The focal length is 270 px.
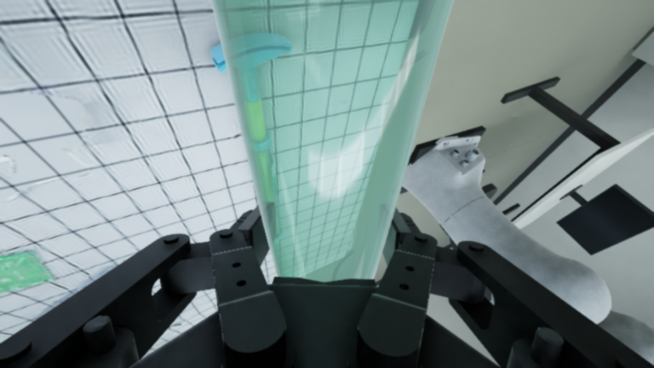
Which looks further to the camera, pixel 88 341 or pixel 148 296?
pixel 148 296

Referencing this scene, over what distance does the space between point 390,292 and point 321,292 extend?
0.020m

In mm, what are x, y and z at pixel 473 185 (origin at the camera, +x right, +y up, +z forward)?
(306, -3, 570)

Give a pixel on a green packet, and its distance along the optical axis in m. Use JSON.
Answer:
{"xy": [20, 273], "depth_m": 0.352}

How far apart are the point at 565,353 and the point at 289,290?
0.219 feet

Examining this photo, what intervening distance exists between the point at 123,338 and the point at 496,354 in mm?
104

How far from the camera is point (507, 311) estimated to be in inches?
3.07

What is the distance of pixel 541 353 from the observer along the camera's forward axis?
0.207ft

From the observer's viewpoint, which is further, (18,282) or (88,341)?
(18,282)

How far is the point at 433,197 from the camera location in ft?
1.923

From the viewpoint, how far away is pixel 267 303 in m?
0.060

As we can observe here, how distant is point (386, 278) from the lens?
74 mm

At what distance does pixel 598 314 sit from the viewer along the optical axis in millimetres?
375

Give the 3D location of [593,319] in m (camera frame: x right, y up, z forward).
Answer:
(0.367, -0.185, 0.376)

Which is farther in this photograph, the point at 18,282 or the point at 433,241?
the point at 18,282

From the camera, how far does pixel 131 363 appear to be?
67 millimetres

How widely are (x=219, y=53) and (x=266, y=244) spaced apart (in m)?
0.194

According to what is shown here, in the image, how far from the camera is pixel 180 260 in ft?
0.320
